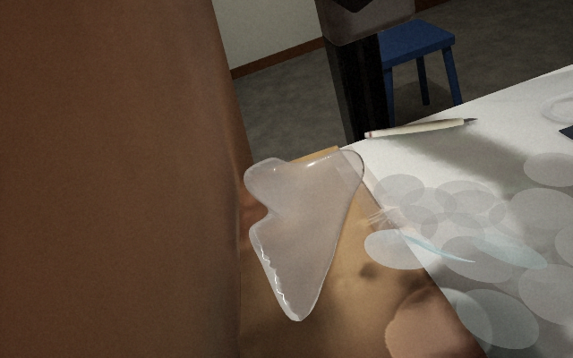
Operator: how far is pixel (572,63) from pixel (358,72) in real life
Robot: Approx. 1.634 m.
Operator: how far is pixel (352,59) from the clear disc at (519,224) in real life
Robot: Approx. 0.589 m.
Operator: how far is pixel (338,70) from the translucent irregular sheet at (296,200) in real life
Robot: Approx. 0.512 m.
